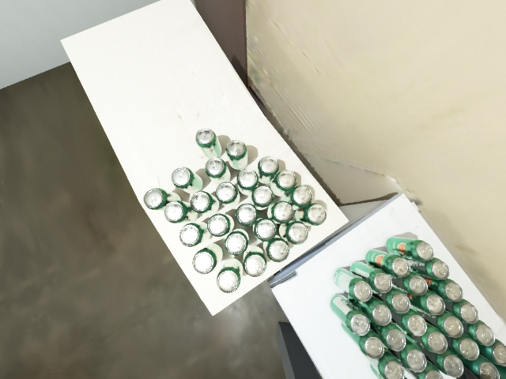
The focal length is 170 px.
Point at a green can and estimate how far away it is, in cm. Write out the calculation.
Location: (217, 229)
Edge pixels: (220, 213), (220, 236)
Size in pixels = 236 - 213 = 23 px
Real size ≈ 6.4 cm
Distance from the camera = focal length · real size / size in pixels = 170 · 6.4 / 23 = 47.3 cm
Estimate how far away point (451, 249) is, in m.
0.691
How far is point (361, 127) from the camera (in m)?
0.768
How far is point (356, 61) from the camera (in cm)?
63.7
